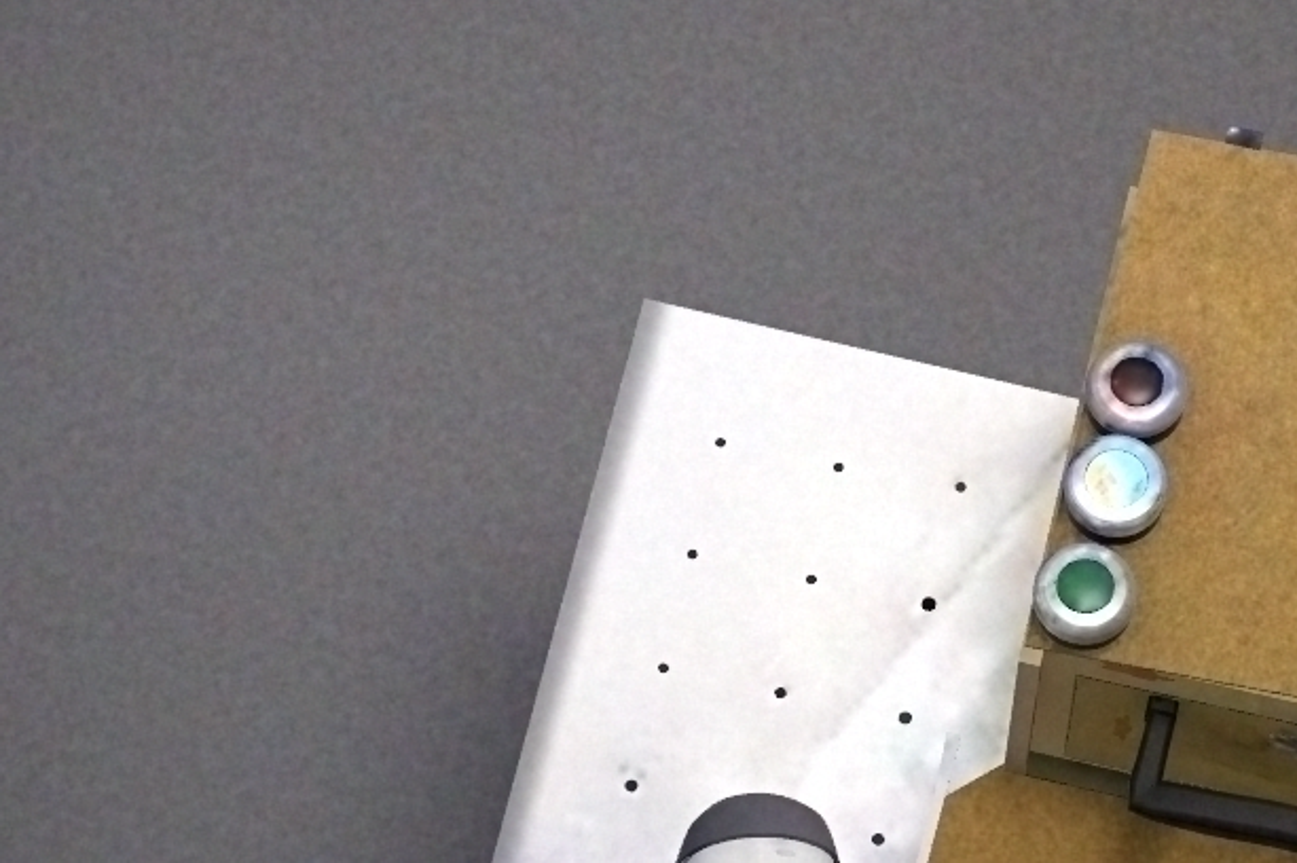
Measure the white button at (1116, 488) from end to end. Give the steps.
Real span ≈ 7.7 cm
Edges: (1116, 435), (1116, 545)
Span in pixels = 545 - 435 = 110 px
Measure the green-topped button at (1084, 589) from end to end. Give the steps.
Real span ≈ 7.5 cm
Edges: (1084, 544), (1084, 650)
Span in pixels = 650 - 544 = 106 px
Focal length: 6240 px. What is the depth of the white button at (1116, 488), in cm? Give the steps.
Distance = focal length · real span / span in pixels = 6240 · 7.7 / 110 = 436.8 cm
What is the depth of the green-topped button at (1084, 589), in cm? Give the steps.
Distance = focal length · real span / span in pixels = 6240 · 7.5 / 106 = 441.5 cm
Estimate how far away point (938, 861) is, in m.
4.546
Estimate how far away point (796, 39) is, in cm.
597.2
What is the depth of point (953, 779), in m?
4.789
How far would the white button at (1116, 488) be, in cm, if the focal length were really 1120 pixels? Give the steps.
Distance = focal length · real span / span in pixels = 1120 · 7.7 / 110 = 78.4 cm
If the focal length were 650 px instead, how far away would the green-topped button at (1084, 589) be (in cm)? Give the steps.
Distance = focal length · real span / span in pixels = 650 · 7.5 / 106 = 46.0 cm
